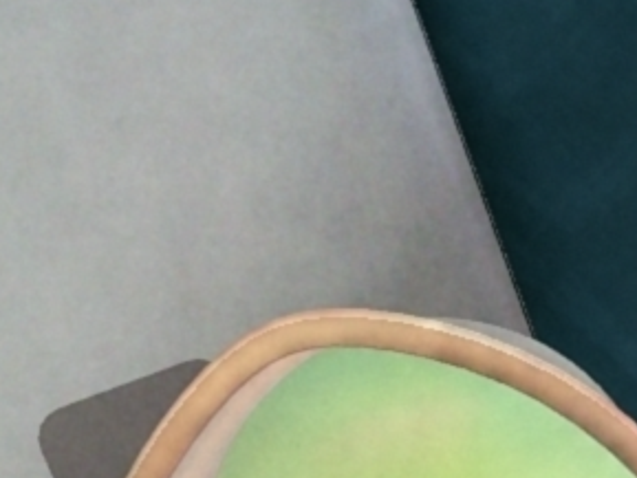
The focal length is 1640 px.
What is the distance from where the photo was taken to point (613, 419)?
4.50 inches

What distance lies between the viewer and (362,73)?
23.1 cm

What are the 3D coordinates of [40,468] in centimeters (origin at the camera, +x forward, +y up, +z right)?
(24.3, -3.4, -4.1)

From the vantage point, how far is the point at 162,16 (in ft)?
0.76

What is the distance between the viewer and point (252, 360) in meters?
0.12

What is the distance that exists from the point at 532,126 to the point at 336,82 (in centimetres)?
3.3

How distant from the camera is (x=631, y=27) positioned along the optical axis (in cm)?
24.1

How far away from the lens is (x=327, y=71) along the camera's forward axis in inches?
9.08

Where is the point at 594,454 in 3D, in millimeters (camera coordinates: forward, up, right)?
(186, -25, 32)

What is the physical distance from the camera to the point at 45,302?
0.784ft

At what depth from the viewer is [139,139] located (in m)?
0.23

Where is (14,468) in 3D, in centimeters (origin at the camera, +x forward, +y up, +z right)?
(24.4, -3.4, -4.5)

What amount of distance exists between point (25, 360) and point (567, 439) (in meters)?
0.09

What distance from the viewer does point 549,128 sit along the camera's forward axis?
0.24 m
